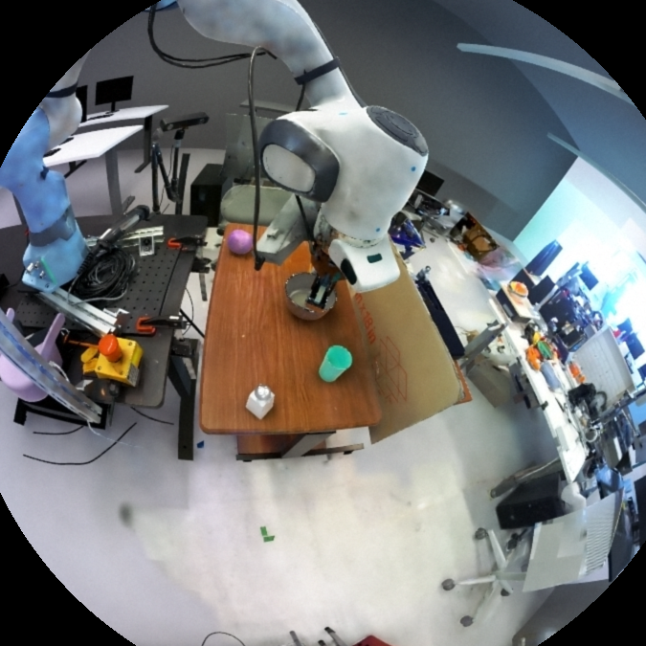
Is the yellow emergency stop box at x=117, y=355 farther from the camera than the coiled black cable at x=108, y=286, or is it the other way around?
The coiled black cable
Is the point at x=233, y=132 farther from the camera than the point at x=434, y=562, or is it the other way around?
The point at x=233, y=132
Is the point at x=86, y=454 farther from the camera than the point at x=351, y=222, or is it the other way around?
The point at x=86, y=454
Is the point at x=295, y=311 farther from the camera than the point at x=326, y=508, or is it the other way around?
The point at x=326, y=508
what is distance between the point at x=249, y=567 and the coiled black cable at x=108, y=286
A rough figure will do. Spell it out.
One hundred twelve centimetres
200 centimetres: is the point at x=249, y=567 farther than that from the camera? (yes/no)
No
